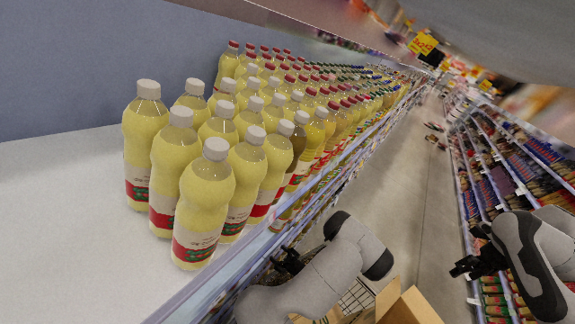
Which has the larger distance to the camera, point (x=239, y=219) or the white cap oil bottles at (x=191, y=175)? point (x=239, y=219)
Which has the larger distance to the camera, point (x=358, y=114) or point (x=250, y=219)? point (x=358, y=114)
Which has the larger distance to the camera, point (x=572, y=218) or point (x=281, y=152)? point (x=572, y=218)
distance from camera to point (x=526, y=263)? Round it. 44 centimeters
I'd like the distance from the camera to point (x=355, y=253). Round it. 54 centimeters
How far is point (x=281, y=152) from the white cap oil bottles at (x=191, y=175)? Round it. 17 centimeters
